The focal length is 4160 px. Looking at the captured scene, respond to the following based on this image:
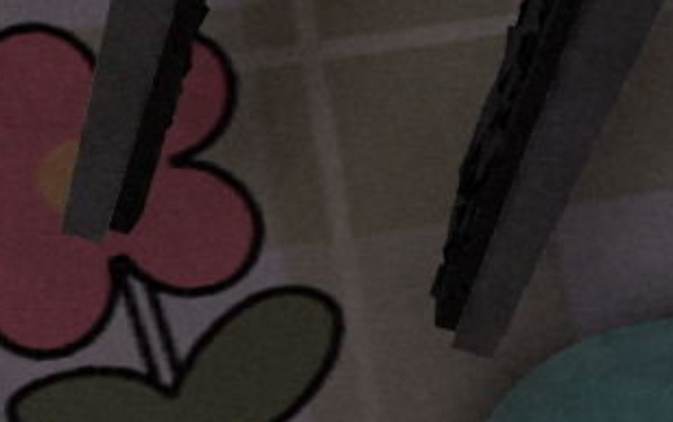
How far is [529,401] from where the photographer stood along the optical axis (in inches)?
17.55

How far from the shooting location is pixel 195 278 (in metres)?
0.46

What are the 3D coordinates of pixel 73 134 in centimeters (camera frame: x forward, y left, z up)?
(46.6, 2.9, 0.9)

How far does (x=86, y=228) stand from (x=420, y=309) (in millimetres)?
91

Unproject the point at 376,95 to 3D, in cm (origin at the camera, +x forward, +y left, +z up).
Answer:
(46.8, -0.5, 1.3)

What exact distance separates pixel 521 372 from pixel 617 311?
0.01m

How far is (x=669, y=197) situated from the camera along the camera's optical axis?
46.5cm

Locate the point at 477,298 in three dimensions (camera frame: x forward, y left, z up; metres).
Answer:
(0.373, -0.013, -0.008)

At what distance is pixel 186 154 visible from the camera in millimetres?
465

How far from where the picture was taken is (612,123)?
46.8 cm

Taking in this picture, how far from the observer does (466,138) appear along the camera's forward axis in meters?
0.47

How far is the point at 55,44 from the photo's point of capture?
0.47 m

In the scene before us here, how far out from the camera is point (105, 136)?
36.7cm

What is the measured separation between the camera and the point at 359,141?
46.6 centimetres
